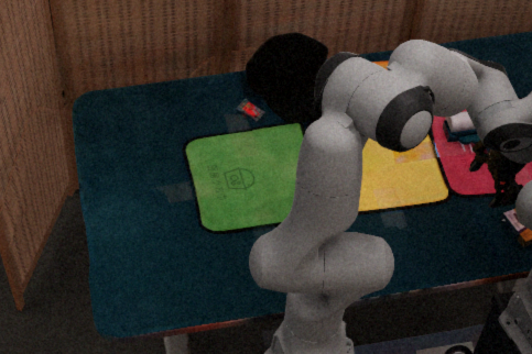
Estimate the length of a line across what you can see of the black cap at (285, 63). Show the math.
Physical size ≈ 21.2 cm
Opposite edges: (279, 116), (290, 33)
Apparent size = √((290 - 279)² + (116 - 33)²) = 84 px
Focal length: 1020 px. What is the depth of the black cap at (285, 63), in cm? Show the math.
Depth = focal length × physical size / apparent size = 1020 × 21.2 / 84 = 257.4 cm
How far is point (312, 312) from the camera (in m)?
1.876
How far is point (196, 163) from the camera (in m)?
2.416
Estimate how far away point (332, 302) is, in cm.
184.1
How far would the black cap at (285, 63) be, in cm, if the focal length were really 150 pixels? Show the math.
Depth = focal length × physical size / apparent size = 150 × 21.2 / 84 = 37.9 cm
